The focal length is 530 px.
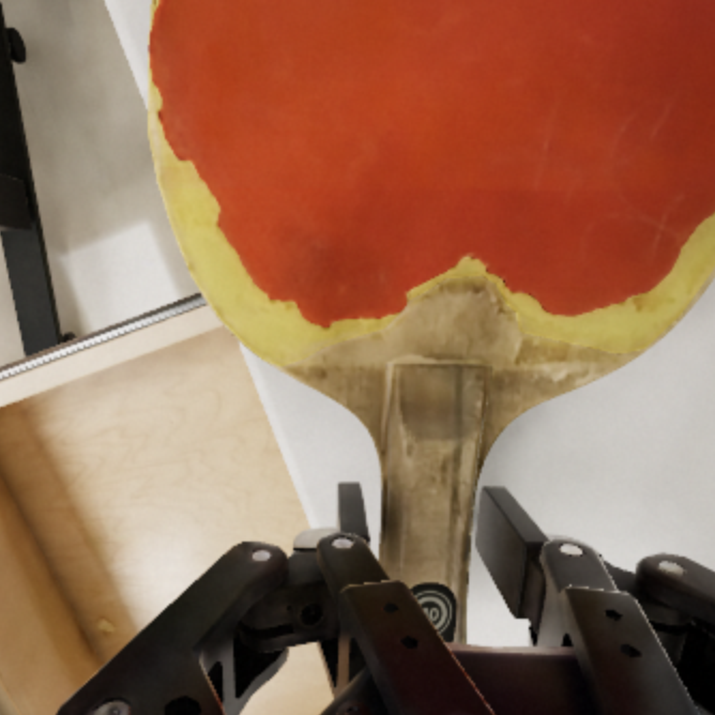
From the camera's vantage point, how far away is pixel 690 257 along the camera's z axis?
0.149 metres

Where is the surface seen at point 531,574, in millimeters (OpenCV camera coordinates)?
(40, 53, 127)

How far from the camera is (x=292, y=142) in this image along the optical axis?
0.134 meters

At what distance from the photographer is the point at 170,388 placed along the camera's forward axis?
347 millimetres

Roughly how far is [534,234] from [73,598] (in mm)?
403

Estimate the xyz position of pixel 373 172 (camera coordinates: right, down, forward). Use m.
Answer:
(0.002, -0.043, 0.137)

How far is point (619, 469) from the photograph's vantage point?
0.679 feet

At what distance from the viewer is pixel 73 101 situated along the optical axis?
945mm

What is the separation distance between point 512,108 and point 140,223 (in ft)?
3.206

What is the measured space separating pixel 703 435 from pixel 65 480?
36.8cm

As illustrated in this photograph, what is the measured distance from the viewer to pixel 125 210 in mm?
980

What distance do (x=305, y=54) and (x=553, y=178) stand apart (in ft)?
0.216

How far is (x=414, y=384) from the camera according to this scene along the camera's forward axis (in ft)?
0.472

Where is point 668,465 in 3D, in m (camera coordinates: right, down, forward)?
(0.113, 0.042, 0.208)

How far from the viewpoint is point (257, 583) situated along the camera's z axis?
0.100m

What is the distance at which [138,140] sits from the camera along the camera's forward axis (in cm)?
96.6

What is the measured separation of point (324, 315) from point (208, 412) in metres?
0.238
